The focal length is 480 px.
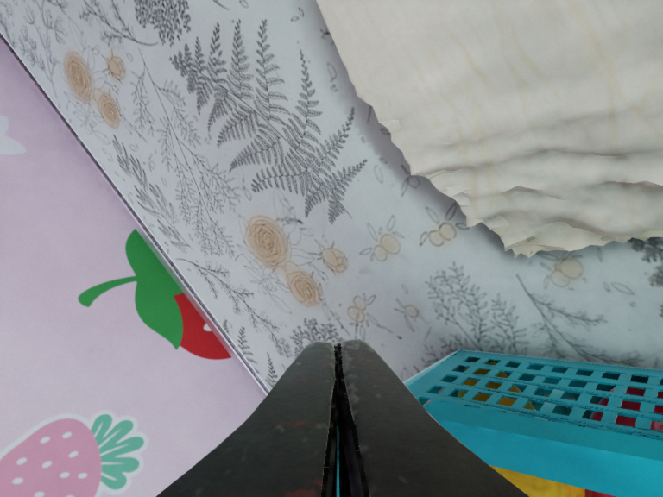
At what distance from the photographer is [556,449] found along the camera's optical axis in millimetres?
140

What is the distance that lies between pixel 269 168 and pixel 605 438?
0.233 meters

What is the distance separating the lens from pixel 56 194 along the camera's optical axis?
43.3cm

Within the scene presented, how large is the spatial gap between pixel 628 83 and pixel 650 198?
0.159ft

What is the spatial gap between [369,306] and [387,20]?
0.175 m

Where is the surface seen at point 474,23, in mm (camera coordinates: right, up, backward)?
(48, 75, -161)

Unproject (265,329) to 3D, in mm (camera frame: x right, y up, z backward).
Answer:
(-51, -63, -376)

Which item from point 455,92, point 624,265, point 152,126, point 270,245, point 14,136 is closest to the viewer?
point 455,92

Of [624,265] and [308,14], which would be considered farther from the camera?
[308,14]

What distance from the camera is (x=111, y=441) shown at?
14.30 inches

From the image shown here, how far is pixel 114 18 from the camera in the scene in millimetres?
338

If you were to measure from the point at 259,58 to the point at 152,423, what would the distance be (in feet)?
0.949

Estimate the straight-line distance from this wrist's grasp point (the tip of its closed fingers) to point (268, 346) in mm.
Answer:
306

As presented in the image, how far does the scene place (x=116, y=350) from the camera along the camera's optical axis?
15.59 inches

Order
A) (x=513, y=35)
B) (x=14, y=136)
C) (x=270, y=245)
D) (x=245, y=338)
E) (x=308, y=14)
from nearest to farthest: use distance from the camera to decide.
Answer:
1. (x=513, y=35)
2. (x=308, y=14)
3. (x=270, y=245)
4. (x=245, y=338)
5. (x=14, y=136)

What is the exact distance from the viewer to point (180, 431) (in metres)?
0.393

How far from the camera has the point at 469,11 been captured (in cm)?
15.9

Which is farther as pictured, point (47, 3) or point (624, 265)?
point (47, 3)

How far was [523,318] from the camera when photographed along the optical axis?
247 mm

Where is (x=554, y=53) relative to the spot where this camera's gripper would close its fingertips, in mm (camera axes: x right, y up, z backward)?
(70, 83, -68)

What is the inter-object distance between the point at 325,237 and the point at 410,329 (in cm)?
7.7

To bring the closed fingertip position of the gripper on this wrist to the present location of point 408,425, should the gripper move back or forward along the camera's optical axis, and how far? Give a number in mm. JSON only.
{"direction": "back", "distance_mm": 36}

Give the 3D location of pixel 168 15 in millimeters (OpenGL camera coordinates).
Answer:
(-104, 148, -308)

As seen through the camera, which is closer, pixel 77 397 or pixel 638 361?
pixel 638 361

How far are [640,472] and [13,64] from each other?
0.566 metres

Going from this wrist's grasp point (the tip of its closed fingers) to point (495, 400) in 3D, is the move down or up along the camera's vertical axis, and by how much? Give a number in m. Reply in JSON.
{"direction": "down", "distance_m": 0.042}

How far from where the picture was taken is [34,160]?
0.437 m
